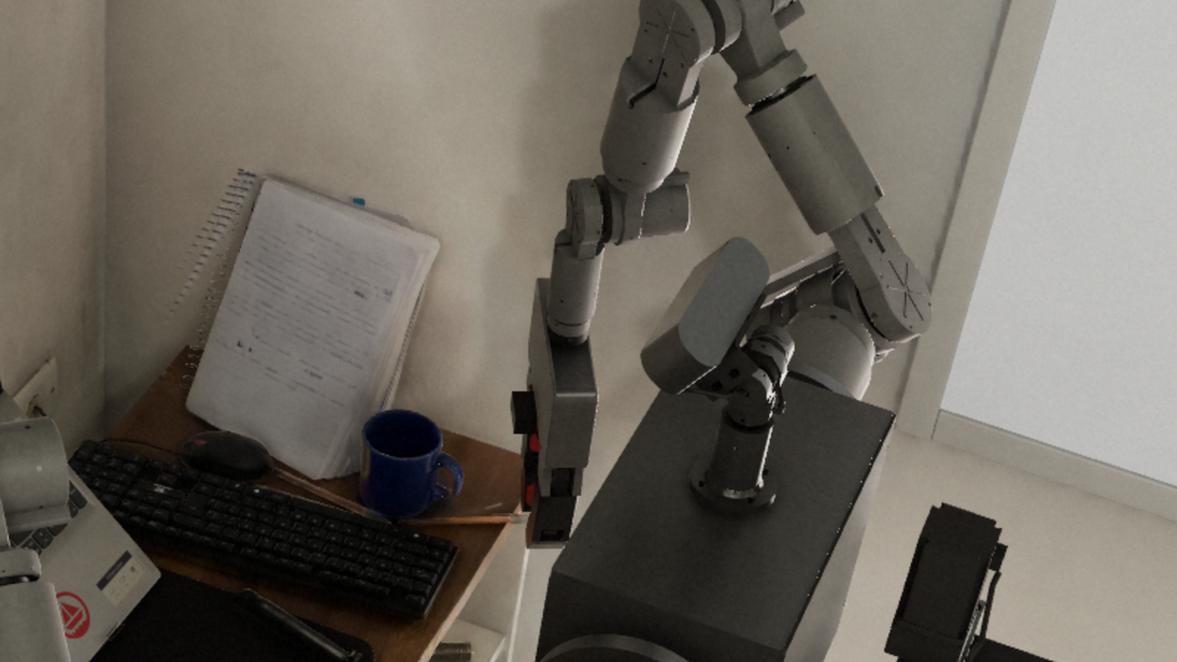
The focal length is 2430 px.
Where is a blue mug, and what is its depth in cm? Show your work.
Pixel: (392, 474)
Edge pixels: (411, 410), (411, 516)
Size in the image = 516 - 410 = 106 px
Real size: about 11.5 cm
Depth = focal length * real size / size in the image = 2430 * 11.5 / 106 = 263.6 cm
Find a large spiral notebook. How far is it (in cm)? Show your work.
Pixel: (339, 305)
Edge pixels: (269, 452), (359, 198)
Size in the image = sqrt((359 - 269)^2 + (452 - 198)^2) = 269 px
Real size: about 29.8 cm
Depth = focal length * real size / size in the image = 2430 * 29.8 / 269 = 269.2 cm
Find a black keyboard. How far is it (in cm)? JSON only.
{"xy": [309, 545], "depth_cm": 254.1}
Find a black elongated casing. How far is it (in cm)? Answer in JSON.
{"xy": [269, 620], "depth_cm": 245.2}
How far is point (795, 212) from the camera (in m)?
2.440
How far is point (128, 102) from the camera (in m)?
2.639
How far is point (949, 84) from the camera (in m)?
2.301
